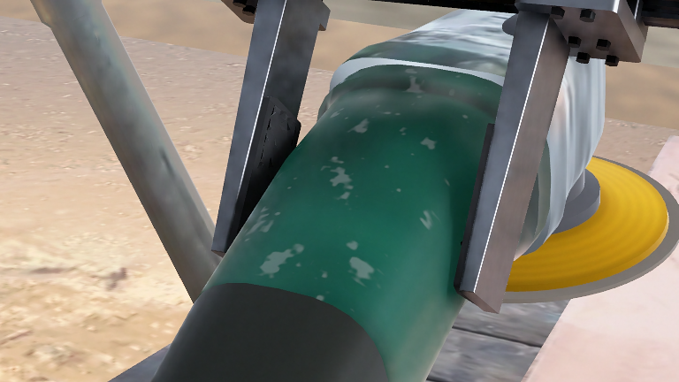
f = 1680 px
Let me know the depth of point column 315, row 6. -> I'd say 0.476 meters.
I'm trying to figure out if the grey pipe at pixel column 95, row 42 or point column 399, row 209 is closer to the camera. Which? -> Point column 399, row 209 is nearer the lens.
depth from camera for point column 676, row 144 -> It's 0.891 meters away.
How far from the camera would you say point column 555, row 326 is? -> Its depth is about 0.616 meters.
